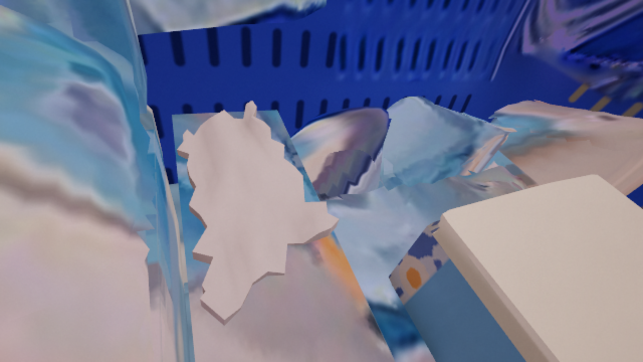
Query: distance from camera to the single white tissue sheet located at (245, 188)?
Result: 5.9 inches
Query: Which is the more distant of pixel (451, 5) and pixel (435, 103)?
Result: pixel (435, 103)
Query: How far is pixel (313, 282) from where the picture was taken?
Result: 5.2 inches
